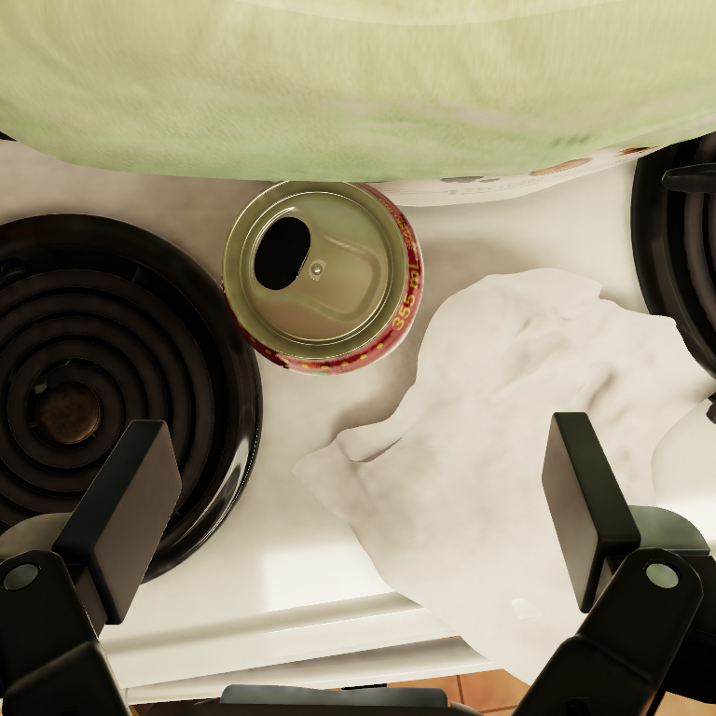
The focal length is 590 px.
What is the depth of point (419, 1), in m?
0.088
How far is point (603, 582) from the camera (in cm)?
10.1
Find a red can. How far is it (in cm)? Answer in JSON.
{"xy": [297, 263], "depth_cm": 27.9}
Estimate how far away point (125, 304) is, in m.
0.294
